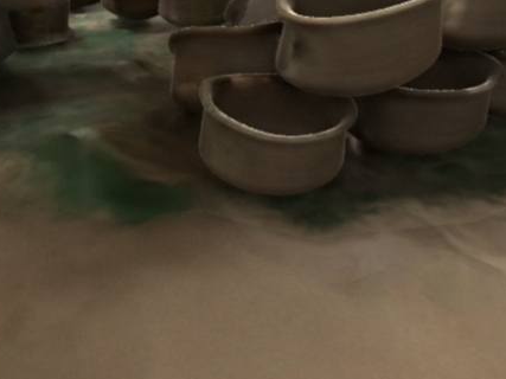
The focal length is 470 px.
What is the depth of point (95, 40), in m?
1.082
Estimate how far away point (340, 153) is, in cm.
54.9
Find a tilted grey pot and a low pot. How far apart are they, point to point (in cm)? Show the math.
Tilted grey pot: pixel (398, 18), depth ≈ 46.0 cm
Low pot: pixel (284, 120), depth ≈ 65.8 cm
Offset in the image plane ≈ 9.2 cm
Depth offset = 65.8 - 46.0 = 19.8 cm
Distance = sqrt(offset in the image plane^2 + depth offset^2) = sqrt(9.2^2 + 19.8^2) = 21.8 cm
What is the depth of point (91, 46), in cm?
104.8
